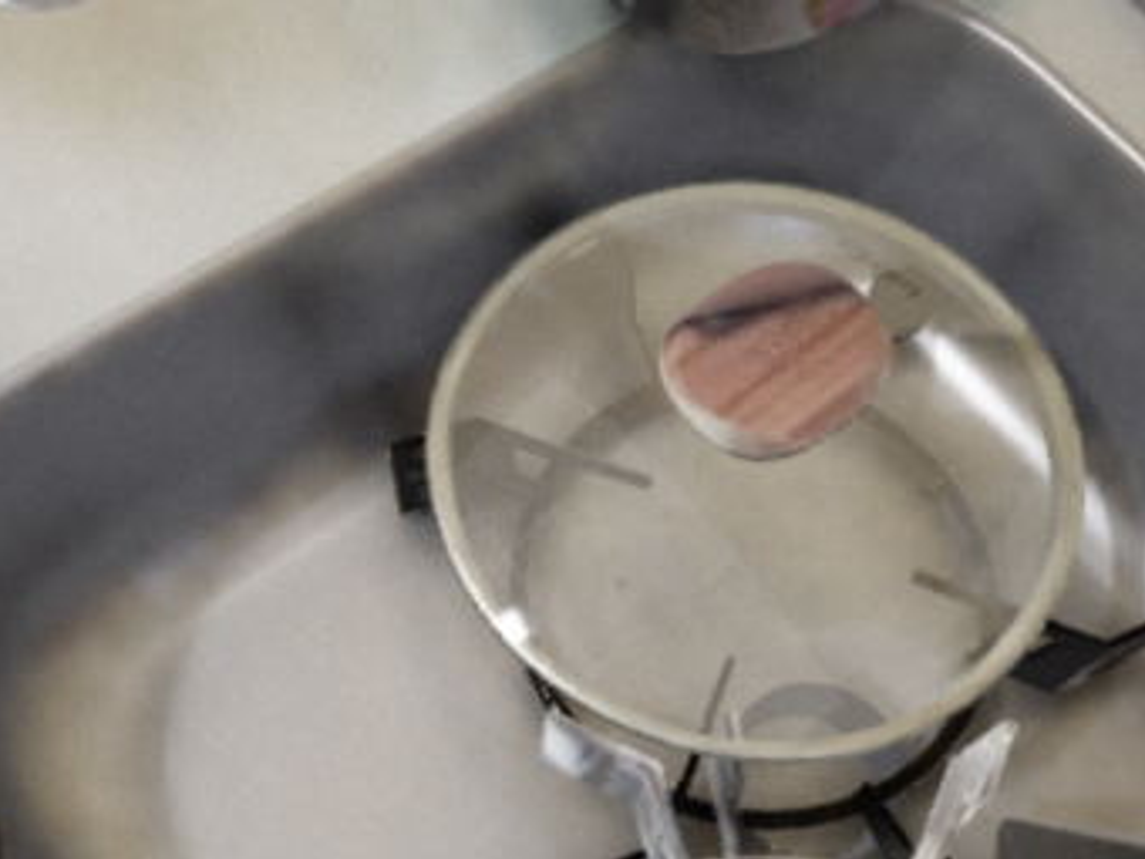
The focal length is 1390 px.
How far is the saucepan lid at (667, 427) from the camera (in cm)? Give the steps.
Actual size: about 18.3 cm
Edges: (461, 324), (1050, 618)
Size in the image = sqrt((1050 - 461)^2 + (618 - 324)^2) = 658 px
Depth = focal length * actual size / size in the image = 1390 * 18.3 / 658 = 38.7 cm
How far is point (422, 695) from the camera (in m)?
0.428
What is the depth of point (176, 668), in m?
0.429
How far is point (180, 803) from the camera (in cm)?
41.2
